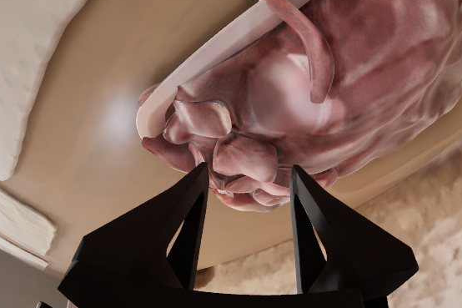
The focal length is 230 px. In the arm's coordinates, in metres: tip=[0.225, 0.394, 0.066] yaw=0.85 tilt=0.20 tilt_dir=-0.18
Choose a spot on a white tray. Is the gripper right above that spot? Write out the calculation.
White tray: pixel (221, 46)
Where the gripper would land: (248, 163)
Error right in the picture ~ -0.012 m
Error up in the picture ~ 0.059 m
Picture right, in the arm's axes = (cos(yaw), sin(yaw)) = (cos(0.85), sin(0.85)) = (0.660, 0.751)
Picture up, in the arm's axes = (-sin(yaw), cos(yaw)) = (-0.751, 0.660)
Move = error right * picture right + error up * picture up = -0.012 * (0.660, 0.751) + 0.059 * (-0.751, 0.660) = (-0.052, 0.030) m
New position = tip + move = (0.225, 0.394) + (-0.052, 0.030) = (0.173, 0.424) m
Length of the move = sqrt((-0.052)**2 + 0.030**2) = 0.060 m
Lined up (within 0.02 m)? 0.060 >= 0.02, so no
